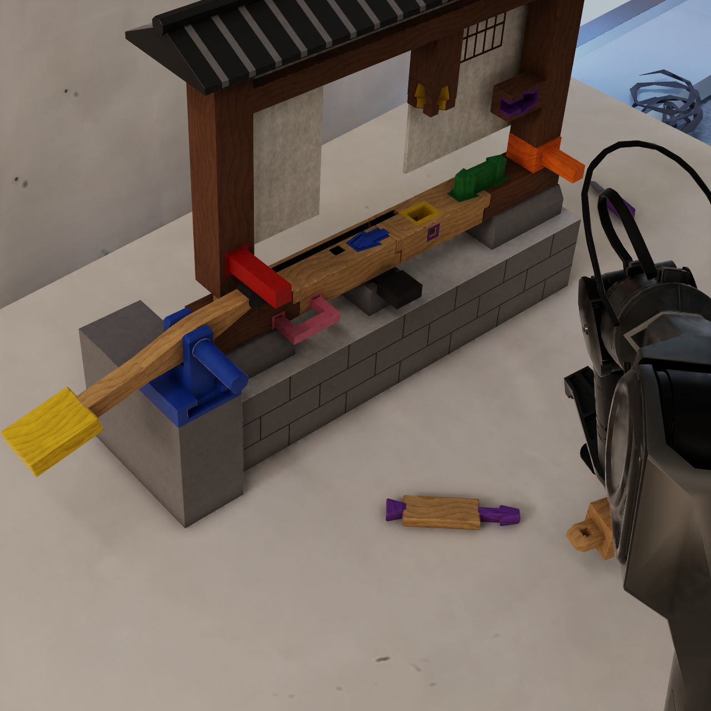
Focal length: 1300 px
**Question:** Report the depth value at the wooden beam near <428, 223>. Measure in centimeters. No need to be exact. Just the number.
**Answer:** 102

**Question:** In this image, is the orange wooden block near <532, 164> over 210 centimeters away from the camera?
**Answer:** No.

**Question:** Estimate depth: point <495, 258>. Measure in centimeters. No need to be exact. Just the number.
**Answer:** 109

